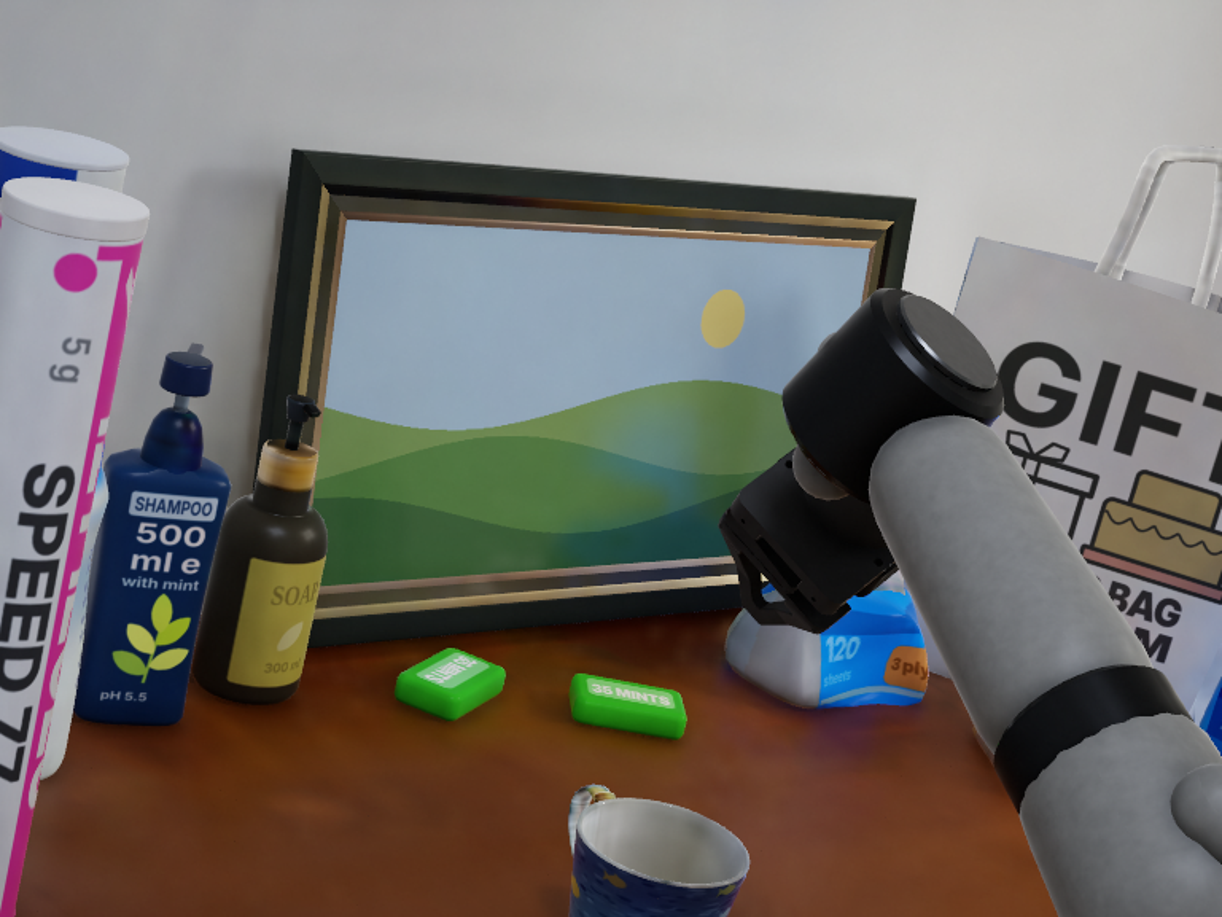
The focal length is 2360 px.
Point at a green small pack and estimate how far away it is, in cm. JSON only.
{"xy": [621, 714], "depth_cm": 162.8}
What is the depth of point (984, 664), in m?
0.773
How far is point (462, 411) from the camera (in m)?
1.685
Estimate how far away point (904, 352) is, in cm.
83.0
